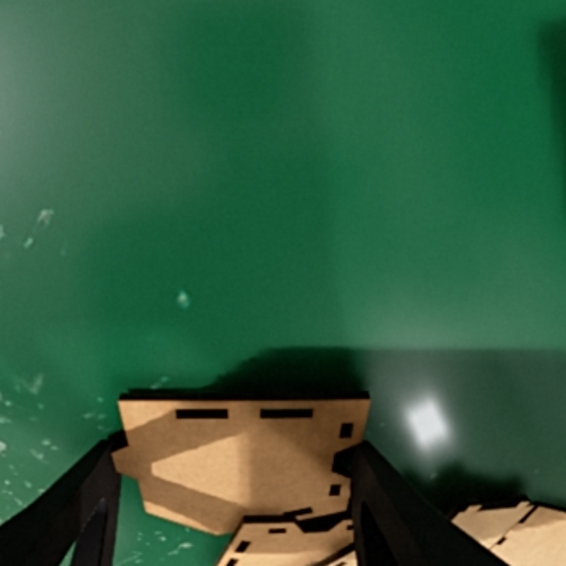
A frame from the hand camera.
### From the camera, how far is the point at x=123, y=434? Reply in plain English.
Looking through the camera, the point at x=123, y=434 is about 108 millimeters away.

### What's the camera depth reading for the slotted tan panel @ x=193, y=460? Reply in plain English.
The depth of the slotted tan panel @ x=193, y=460 is 107 millimeters.

### Check which of the point at x=553, y=143 and the point at x=372, y=391 is farther from the camera. Reply in plain English.
Between the point at x=553, y=143 and the point at x=372, y=391, the more distant from the lens is the point at x=372, y=391.

### Distance of the point at x=2, y=85 relative to the slotted tan panel @ x=193, y=460? Reply in plain English.
Between the slotted tan panel @ x=193, y=460 and the point at x=2, y=85, the distance is 91 millimeters.

### Report the point-to-point distance between the point at x=259, y=154 and the point at x=372, y=391. Reply in plain English.
The estimated distance from the point at x=372, y=391 to the point at x=259, y=154 is 58 millimeters.

### Checking: how far is the point at x=12, y=319 from my camera right now? Reply in plain English.
The point at x=12, y=319 appears at a camera distance of 91 millimeters.

### Distance from the point at x=12, y=319 to the point at x=123, y=434? Reply in plain English.
A straight line from the point at x=123, y=434 to the point at x=12, y=319 would be 39 millimeters long.

